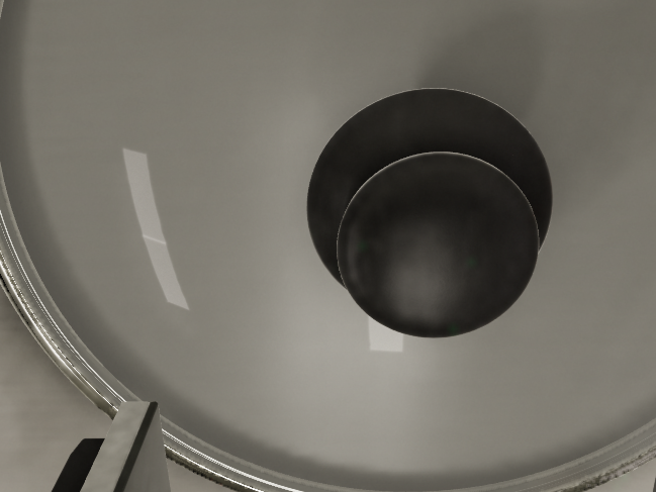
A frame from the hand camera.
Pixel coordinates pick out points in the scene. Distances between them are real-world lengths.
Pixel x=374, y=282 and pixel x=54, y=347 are four inches apart.
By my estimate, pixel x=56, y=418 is ten inches from the camera.
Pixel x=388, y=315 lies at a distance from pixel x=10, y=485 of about seven inches.
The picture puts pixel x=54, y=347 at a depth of nine inches.
